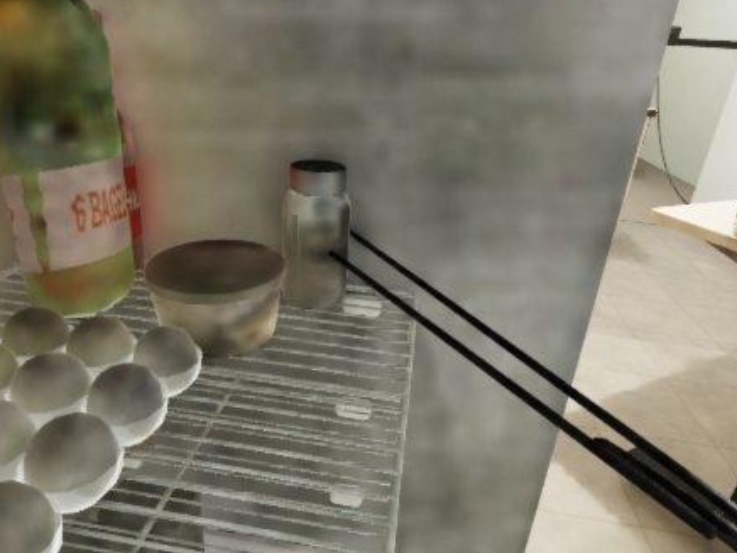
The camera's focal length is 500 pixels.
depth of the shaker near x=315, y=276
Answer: 47.6 cm
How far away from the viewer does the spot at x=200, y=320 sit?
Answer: 38.5 cm
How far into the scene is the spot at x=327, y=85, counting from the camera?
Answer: 47.3 cm
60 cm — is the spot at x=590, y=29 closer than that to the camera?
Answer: Yes
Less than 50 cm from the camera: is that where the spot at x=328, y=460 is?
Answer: Yes
